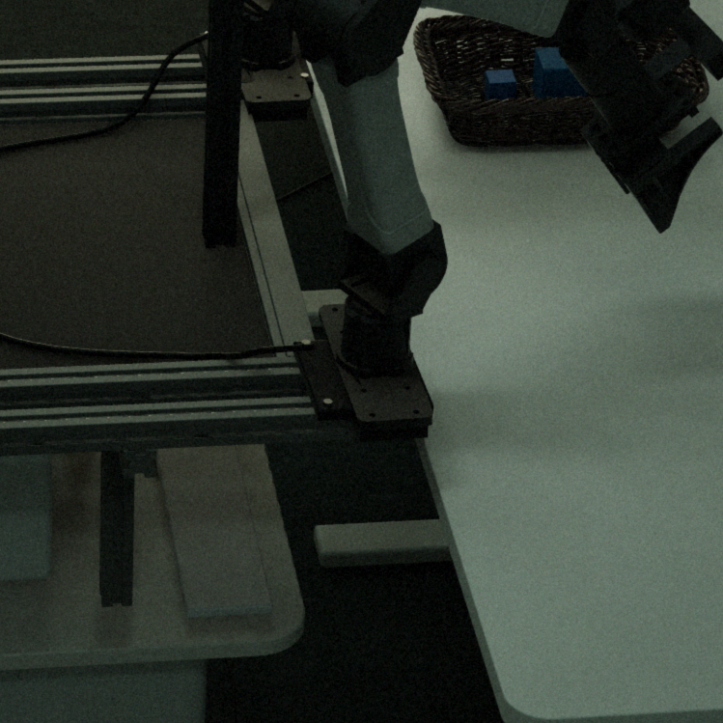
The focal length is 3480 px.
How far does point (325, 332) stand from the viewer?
3.217 m

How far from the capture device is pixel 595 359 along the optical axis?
10.974 ft

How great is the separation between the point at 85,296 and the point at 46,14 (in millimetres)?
2304

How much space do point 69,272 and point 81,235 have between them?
0.241 feet

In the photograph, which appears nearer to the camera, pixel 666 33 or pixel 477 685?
pixel 666 33

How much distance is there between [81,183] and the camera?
3.515 meters

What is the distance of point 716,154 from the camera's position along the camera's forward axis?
370.5 cm

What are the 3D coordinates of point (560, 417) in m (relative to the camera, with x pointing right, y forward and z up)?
(0.186, 3.255, -0.052)

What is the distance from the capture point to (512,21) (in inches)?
119.84

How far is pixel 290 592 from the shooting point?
3.457 m

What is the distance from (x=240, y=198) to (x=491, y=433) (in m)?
0.412

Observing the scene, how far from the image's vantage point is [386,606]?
425.7cm

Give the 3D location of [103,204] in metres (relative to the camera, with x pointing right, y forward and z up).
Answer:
(-0.259, 3.482, 0.158)

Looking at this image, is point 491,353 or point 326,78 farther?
point 491,353

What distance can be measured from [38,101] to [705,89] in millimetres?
704

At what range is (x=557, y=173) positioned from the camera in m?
3.654

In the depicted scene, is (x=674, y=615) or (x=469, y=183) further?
(x=469, y=183)
